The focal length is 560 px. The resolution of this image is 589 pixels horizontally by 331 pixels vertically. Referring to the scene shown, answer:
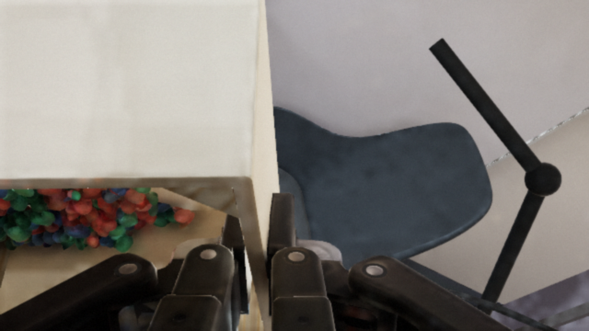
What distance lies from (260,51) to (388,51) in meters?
1.516

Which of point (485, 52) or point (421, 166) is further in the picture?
point (421, 166)

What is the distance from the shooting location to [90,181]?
11.0 centimetres

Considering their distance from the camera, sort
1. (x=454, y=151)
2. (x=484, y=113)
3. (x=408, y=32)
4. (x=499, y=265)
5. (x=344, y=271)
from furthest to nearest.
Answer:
1. (x=454, y=151)
2. (x=408, y=32)
3. (x=499, y=265)
4. (x=484, y=113)
5. (x=344, y=271)

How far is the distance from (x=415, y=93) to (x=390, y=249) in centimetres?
49.3

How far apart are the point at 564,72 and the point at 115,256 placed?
182.9 centimetres

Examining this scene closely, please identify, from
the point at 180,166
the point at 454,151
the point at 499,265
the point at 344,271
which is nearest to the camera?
the point at 180,166

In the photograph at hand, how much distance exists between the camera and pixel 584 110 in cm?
185.4

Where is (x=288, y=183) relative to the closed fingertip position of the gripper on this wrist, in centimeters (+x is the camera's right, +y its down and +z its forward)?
(-0.9, 4.0, 158.8)

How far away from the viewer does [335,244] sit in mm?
1693

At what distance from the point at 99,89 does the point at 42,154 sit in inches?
0.72

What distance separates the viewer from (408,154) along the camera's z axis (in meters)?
1.770

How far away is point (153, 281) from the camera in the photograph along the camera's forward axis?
0.427 ft

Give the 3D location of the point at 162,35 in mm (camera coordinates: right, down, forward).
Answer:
(-30, -30, 128)

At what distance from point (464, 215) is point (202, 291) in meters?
1.545

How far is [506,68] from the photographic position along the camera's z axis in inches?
66.33

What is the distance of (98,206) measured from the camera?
228mm

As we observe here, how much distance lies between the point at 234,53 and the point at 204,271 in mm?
50

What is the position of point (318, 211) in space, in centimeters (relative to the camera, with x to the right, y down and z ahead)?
(7.8, 14.8, 179.1)

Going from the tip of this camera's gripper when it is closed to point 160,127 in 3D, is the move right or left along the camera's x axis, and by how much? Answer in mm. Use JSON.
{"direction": "left", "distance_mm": 18}

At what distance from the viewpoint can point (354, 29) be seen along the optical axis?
1.526 m

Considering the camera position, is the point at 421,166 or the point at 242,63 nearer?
the point at 242,63

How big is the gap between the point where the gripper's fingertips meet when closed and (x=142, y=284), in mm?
61

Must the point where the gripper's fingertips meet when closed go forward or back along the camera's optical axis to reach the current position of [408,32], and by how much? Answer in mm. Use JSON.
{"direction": "forward", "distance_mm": 1366}

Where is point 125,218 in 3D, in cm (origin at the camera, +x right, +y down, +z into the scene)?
(-7.0, 2.2, 23.2)

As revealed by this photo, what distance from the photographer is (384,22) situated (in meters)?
1.515

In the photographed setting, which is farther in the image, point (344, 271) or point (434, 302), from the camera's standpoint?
point (344, 271)
